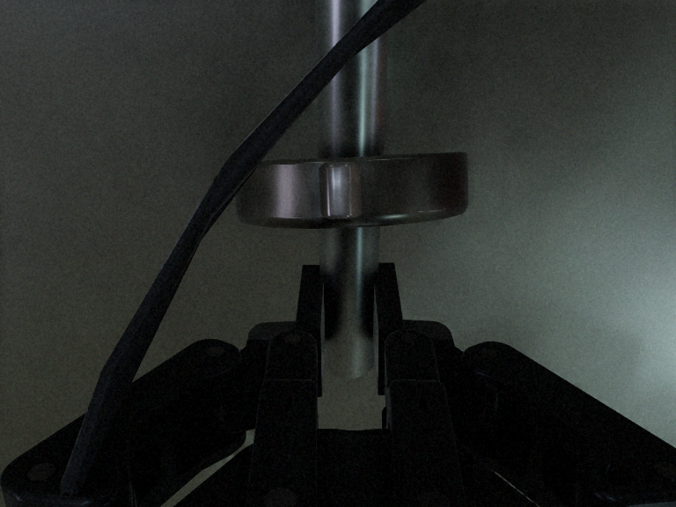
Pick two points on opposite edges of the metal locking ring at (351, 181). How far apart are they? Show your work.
Actual span ≈ 1.7 cm
Edge pixels: (350, 157), (353, 227)
Span in pixels = √((353 - 350)² + (227 - 157)²) = 70 px
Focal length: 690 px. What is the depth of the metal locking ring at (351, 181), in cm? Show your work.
Depth = focal length × actual span / span in pixels = 690 × 1.7 / 70 = 16.8 cm
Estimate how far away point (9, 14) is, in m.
0.26
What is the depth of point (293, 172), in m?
0.17
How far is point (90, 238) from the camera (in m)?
0.31
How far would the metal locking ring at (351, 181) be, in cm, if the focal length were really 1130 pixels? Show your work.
Depth = focal length × actual span / span in pixels = 1130 × 1.7 / 70 = 27.4 cm
